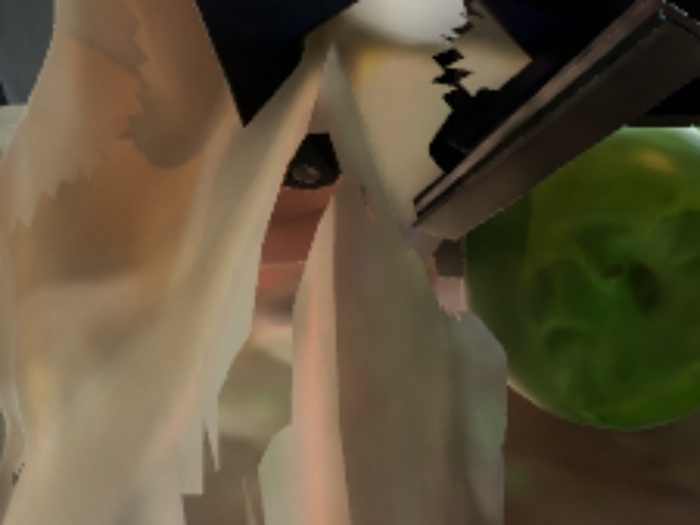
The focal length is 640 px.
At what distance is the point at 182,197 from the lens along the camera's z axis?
0.427 ft

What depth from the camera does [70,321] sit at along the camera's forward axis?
12.4 cm

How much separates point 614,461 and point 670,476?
0.014 m

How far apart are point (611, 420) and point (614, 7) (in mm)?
95

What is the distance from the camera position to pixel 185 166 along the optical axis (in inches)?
5.28

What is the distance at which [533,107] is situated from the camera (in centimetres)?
8.3

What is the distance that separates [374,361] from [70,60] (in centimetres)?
18.0

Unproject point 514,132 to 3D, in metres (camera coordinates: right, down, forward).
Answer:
(0.024, -0.018, 0.088)

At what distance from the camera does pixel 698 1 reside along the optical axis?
66mm

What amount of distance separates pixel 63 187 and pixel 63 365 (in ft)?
0.163

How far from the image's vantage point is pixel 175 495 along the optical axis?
56 millimetres

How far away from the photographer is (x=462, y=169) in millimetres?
99

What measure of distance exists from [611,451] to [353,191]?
0.124 meters

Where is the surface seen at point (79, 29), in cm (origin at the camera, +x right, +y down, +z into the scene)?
(-7.1, -6.4, 19.7)

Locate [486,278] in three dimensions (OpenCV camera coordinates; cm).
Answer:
(3.1, 0.4, 14.0)

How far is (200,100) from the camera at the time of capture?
135 mm

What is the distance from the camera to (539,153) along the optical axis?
0.088 m
